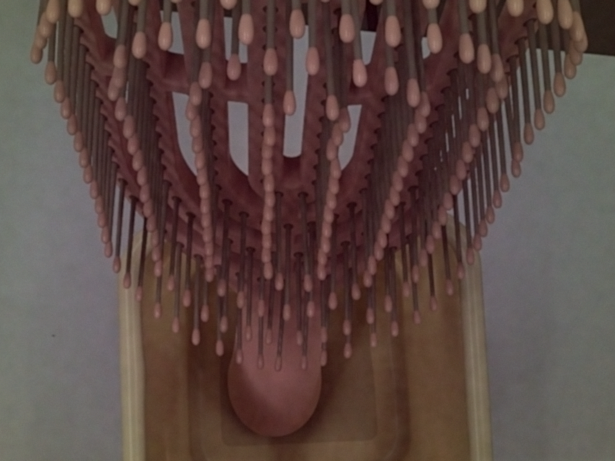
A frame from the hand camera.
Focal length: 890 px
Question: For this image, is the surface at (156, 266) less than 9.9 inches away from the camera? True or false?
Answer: true

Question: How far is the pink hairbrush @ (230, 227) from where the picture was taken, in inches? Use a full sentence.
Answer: In this image, the depth of the pink hairbrush @ (230, 227) is roughly 7.0 inches.

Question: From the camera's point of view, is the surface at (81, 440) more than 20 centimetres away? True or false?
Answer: true

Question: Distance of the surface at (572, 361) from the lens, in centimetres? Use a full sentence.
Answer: The surface at (572, 361) has a depth from the camera of 30.4 centimetres.

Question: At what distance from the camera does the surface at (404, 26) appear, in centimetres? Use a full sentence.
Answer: Measured from the camera, the surface at (404, 26) is 11.0 centimetres away.

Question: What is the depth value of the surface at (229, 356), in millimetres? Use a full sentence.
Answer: The distance between the lens and the surface at (229, 356) is 295 millimetres.

